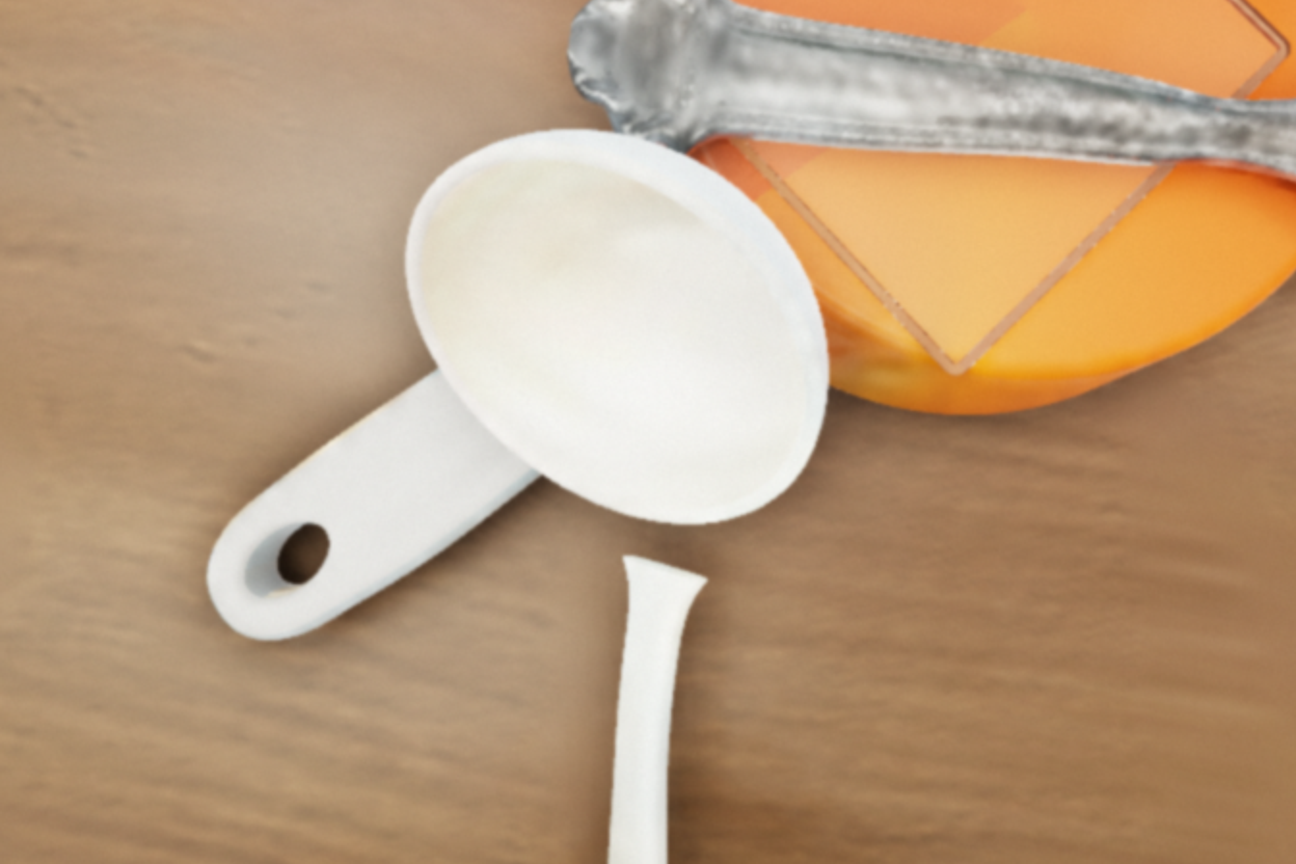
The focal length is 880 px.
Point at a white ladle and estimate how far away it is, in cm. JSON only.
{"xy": [668, 378], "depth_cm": 11.0}
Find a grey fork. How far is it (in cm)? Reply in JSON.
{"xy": [724, 70], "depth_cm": 9.4}
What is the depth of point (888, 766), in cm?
12.0
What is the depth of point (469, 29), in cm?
13.0
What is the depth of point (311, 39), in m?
0.130
